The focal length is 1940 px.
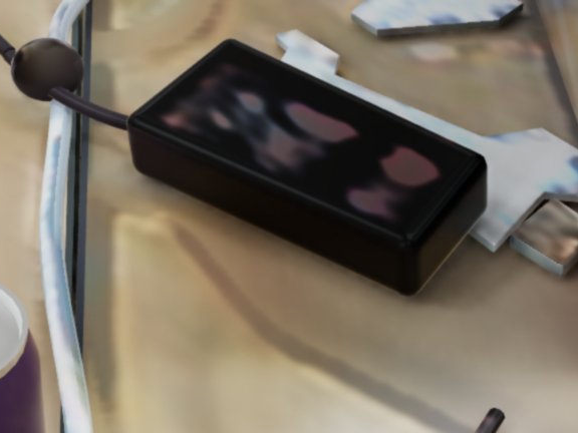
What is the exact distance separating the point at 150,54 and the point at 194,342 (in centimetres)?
19.5

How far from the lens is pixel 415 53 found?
833 millimetres

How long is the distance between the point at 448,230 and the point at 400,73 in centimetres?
14.1

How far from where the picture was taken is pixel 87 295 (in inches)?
27.37

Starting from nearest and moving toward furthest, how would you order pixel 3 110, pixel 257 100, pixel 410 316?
pixel 410 316, pixel 257 100, pixel 3 110

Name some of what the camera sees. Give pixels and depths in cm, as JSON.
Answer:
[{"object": "small rectangular block", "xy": [536, 238], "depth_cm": 71.2}, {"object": "charger", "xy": [332, 148], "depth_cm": 71.4}]

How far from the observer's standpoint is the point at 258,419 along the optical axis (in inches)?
25.28

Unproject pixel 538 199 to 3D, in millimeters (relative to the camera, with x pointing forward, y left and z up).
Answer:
(737, -95, 6)

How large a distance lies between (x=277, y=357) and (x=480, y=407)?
7.2 centimetres

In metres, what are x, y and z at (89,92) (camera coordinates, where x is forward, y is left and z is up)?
(0.806, 0.083, 0.051)

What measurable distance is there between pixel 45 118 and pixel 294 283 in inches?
6.12

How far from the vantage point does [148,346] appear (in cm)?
67.2

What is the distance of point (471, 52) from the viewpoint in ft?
2.738

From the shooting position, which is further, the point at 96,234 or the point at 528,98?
the point at 528,98

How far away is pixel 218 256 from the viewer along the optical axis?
0.715m

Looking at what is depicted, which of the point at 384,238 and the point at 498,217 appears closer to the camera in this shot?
the point at 384,238

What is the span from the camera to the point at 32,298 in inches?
27.68

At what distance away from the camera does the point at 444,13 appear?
0.851m
